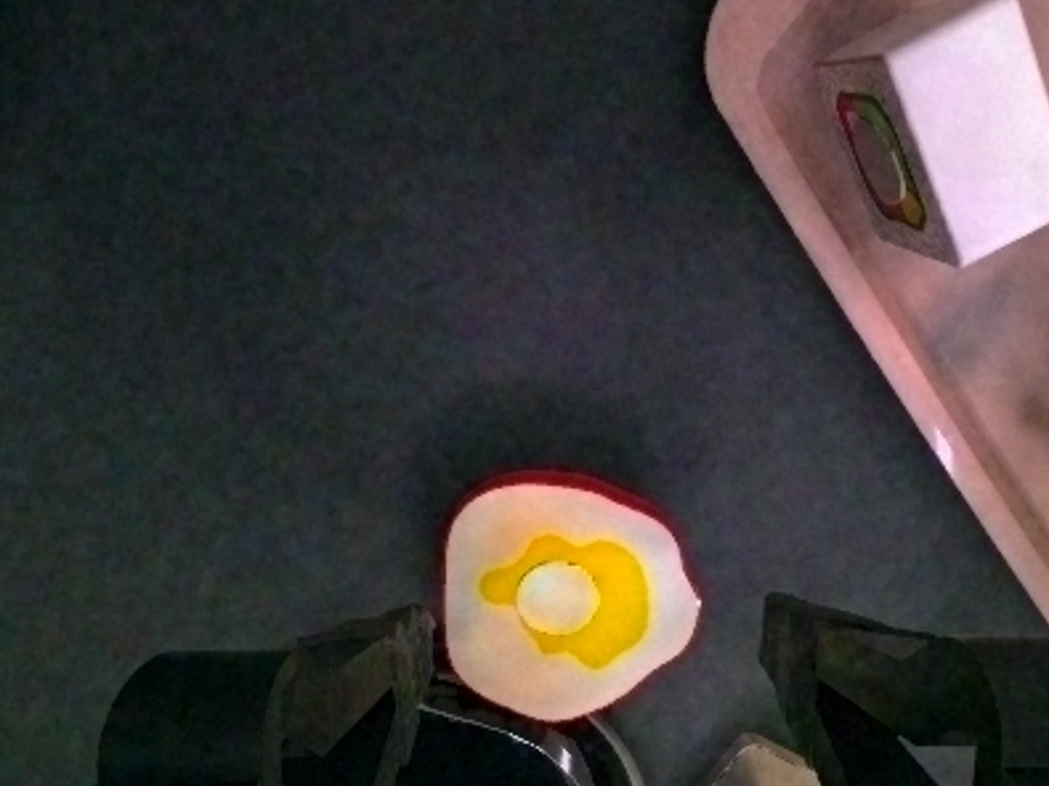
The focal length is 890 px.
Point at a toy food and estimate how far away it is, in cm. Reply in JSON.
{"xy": [564, 564], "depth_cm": 17.8}
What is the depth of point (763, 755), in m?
0.218
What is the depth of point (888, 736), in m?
0.146
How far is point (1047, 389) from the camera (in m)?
0.195
